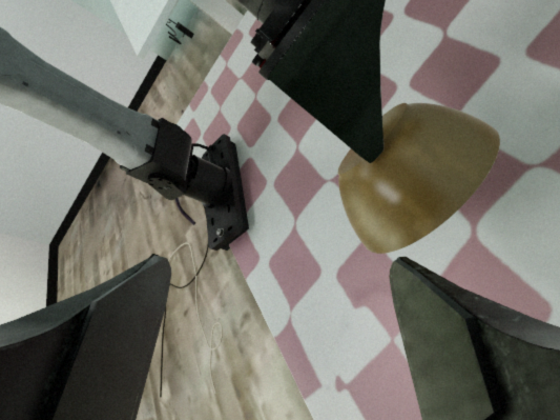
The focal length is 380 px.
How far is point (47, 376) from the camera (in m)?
0.08
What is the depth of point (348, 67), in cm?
20.9
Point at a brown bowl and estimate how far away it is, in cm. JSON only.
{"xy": [438, 183], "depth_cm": 22.2}
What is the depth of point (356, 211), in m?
0.26
